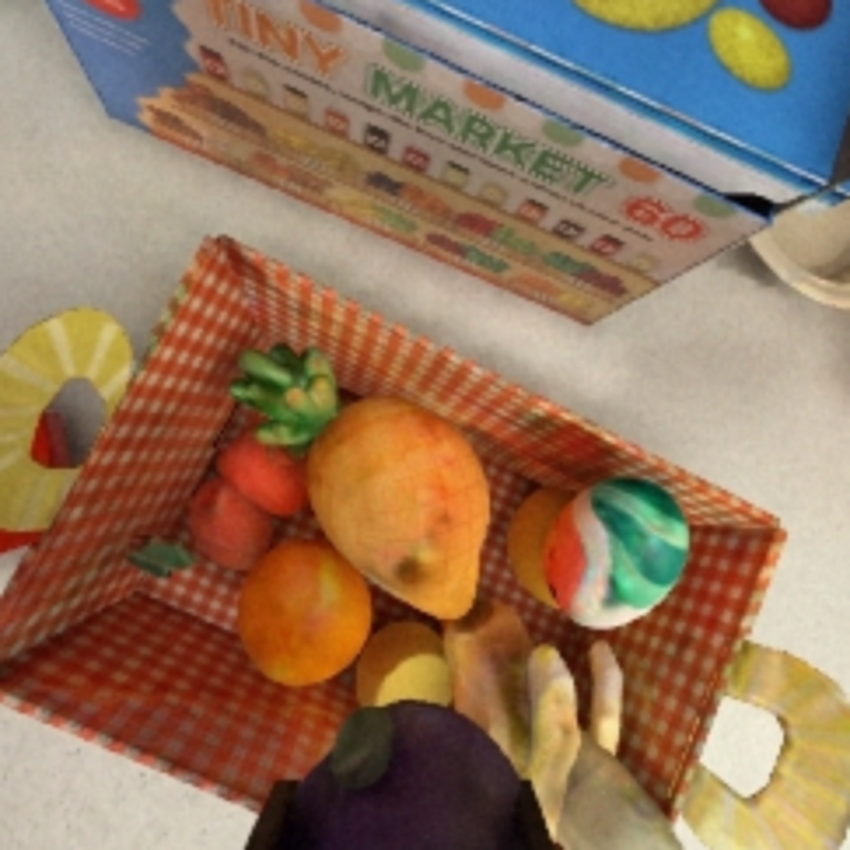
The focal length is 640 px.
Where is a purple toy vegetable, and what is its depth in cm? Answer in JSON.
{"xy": [442, 795], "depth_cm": 15.1}
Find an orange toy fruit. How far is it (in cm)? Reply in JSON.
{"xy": [372, 449], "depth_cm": 25.1}
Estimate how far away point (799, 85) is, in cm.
19.7
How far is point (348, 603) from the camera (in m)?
0.265
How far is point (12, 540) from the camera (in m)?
0.287
